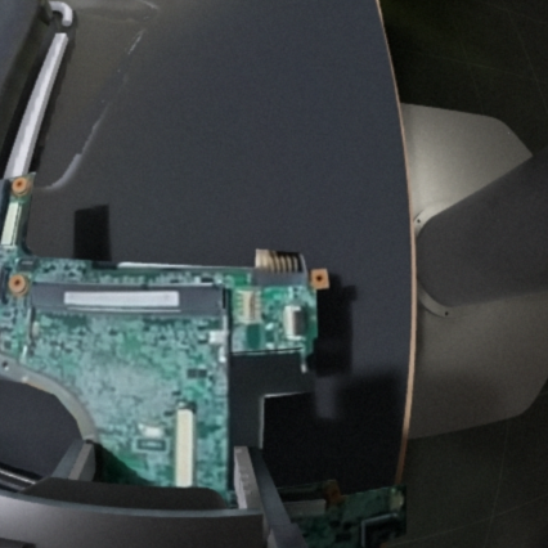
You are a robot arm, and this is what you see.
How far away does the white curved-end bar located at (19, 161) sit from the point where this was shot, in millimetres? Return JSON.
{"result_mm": 176}
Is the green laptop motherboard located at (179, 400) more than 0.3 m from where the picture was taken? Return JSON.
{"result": false}
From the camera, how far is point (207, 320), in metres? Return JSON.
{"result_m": 0.133}
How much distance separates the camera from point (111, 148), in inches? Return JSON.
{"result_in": 7.7}
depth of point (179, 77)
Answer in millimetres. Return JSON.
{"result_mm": 208}
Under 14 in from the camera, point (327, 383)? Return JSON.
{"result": true}
